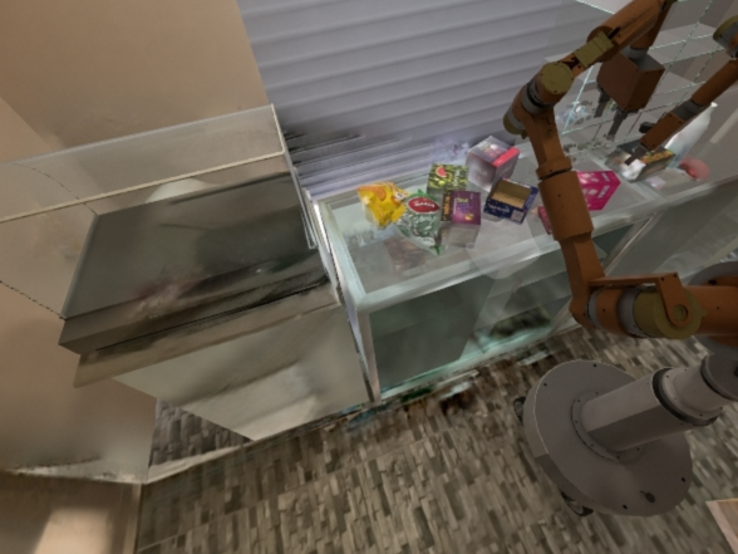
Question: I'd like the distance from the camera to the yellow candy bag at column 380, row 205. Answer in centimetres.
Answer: 94.2 cm

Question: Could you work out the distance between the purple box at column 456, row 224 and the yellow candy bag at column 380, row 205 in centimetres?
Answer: 23.2 cm

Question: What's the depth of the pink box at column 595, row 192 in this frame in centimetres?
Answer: 91.2 cm

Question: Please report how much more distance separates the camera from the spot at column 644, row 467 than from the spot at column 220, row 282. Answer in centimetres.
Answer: 42.6 cm

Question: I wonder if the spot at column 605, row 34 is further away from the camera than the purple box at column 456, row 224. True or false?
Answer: false

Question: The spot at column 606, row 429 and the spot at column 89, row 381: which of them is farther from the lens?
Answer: the spot at column 606, row 429

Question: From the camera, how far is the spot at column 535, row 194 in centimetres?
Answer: 94.4 cm

